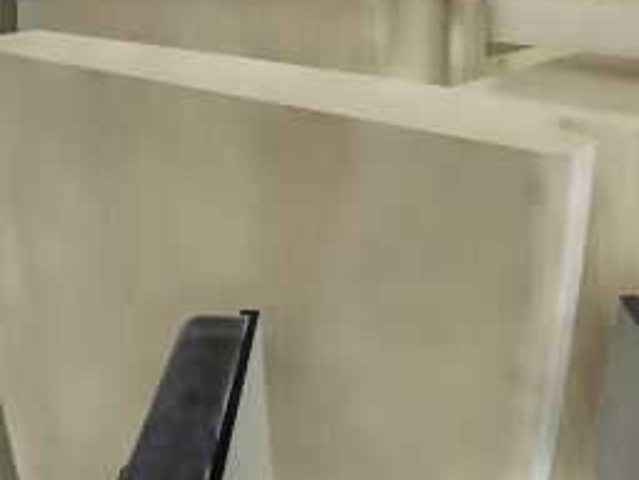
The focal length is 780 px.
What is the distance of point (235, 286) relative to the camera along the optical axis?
91mm

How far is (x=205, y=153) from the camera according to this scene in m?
0.09

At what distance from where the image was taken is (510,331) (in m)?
0.07

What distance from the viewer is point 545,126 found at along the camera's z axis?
0.07m

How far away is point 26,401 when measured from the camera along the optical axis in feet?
0.47

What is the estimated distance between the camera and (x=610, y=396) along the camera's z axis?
2.89 inches

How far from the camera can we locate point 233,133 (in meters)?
0.08

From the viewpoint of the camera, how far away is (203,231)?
0.09m

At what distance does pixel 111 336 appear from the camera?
11.3 centimetres
